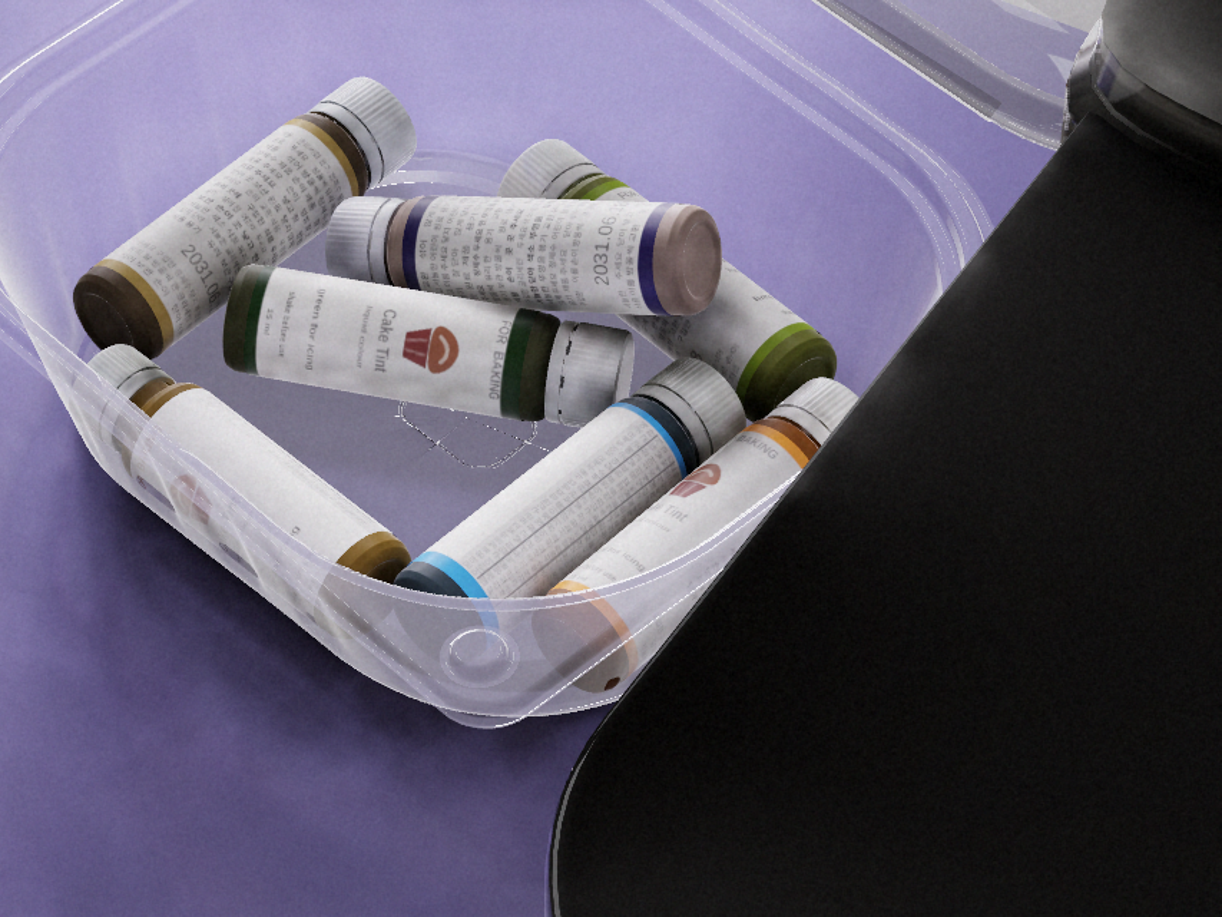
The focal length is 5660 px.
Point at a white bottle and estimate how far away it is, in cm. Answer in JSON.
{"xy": [285, 185], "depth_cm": 113.5}
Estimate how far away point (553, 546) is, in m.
1.07
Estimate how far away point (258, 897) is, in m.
1.05
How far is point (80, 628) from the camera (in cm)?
109.1
